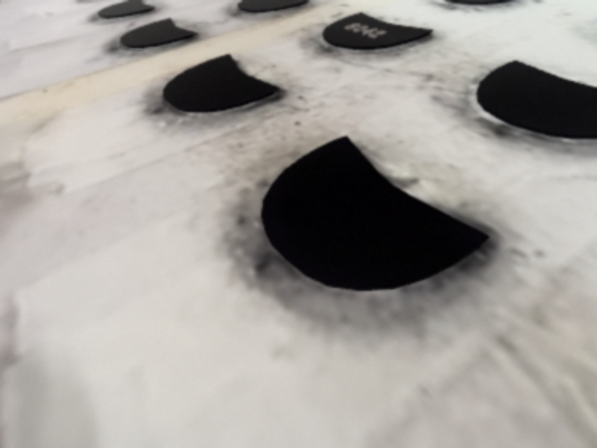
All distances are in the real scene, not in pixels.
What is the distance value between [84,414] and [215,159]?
7.2 cm

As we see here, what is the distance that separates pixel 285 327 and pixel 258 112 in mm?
86

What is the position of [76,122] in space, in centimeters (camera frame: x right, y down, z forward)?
(-9.0, -4.1, 13.3)

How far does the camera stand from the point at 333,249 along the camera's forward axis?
0.070m

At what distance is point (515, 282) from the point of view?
0.062m

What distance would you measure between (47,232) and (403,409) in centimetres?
9.6

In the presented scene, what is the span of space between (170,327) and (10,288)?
43mm

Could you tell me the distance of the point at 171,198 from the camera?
3.63 inches

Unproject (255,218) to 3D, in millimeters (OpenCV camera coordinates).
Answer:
(-11, -1, 83)

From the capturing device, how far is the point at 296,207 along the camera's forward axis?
0.081m

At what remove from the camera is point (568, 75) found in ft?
0.367

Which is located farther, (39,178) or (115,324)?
(39,178)

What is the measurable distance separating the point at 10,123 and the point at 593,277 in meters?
0.205

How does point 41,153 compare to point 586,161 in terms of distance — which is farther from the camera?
point 41,153

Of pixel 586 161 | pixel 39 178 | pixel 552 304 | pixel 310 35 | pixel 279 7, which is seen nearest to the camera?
pixel 552 304

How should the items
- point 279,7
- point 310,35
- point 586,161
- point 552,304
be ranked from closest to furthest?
point 552,304 → point 586,161 → point 310,35 → point 279,7

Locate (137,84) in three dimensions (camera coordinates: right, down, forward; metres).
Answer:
(-0.076, -0.066, 0.155)

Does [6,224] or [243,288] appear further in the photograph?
[6,224]

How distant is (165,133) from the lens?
4.65 inches

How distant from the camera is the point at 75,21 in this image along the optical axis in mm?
265

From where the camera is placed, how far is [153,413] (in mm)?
55

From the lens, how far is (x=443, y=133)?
98mm

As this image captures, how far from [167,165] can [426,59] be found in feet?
0.377
